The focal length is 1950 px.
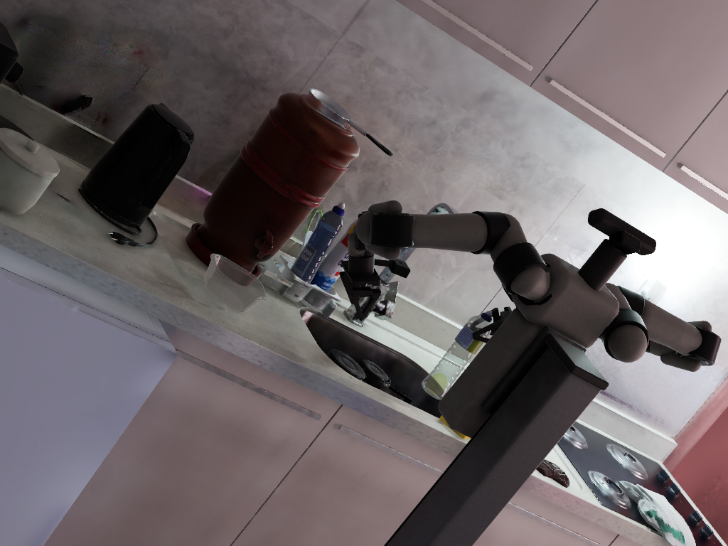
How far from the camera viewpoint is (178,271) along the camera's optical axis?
417.9cm

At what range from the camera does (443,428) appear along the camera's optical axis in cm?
444.3

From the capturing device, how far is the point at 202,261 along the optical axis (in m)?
4.331

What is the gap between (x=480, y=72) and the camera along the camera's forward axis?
181.02 inches

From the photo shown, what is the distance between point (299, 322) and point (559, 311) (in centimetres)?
70.1

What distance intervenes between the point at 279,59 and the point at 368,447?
2.937ft

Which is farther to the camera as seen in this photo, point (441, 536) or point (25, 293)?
point (441, 536)

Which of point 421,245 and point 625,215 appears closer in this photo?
point 421,245

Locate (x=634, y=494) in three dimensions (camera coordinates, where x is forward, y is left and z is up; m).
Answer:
(4.950, -0.686, -0.562)

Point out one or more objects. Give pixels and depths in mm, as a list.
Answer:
- sink caddy [290,281]: 4478 mm
- black appliance [136,166]: 4126 mm
- terracotta water filter [251,230]: 4294 mm
- clear bottle [439,389]: 4512 mm
- clear dish [229,282]: 4150 mm

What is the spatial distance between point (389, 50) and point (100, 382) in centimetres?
112.3

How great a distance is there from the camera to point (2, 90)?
4.166m

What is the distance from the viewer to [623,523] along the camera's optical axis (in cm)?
478.1

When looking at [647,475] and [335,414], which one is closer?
[335,414]

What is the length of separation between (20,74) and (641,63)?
4.476 feet

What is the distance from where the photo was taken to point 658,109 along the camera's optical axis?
4420 millimetres

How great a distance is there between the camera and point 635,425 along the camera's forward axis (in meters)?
5.370

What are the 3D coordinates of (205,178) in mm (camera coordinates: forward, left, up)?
(4484, 365, 218)
